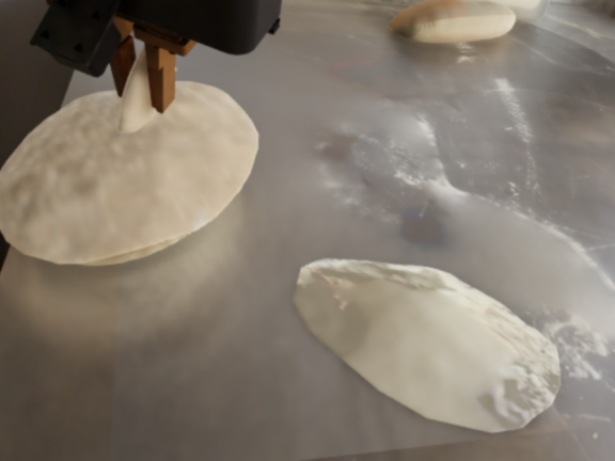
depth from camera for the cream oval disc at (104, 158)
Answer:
322 mm.
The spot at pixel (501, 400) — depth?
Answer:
291 mm.
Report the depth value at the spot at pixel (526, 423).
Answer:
287 mm.
